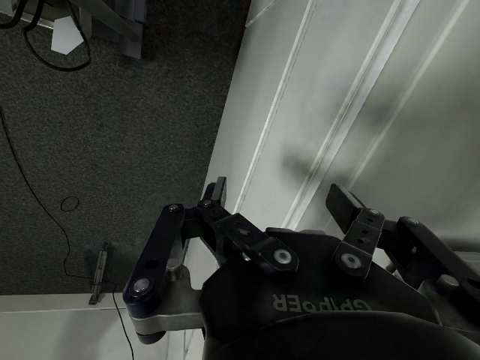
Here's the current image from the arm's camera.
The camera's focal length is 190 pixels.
**Question:** The cabinet drawer located at (324, 77) - right of the hand or not?
**Answer:** Yes

**Question:** The point at (330, 88) - right of the hand or not?
**Answer:** Yes

**Question:** The point at (238, 130) - right of the hand or not?
**Answer:** No

**Question:** The point at (345, 152) - right of the hand or not?
**Answer:** Yes

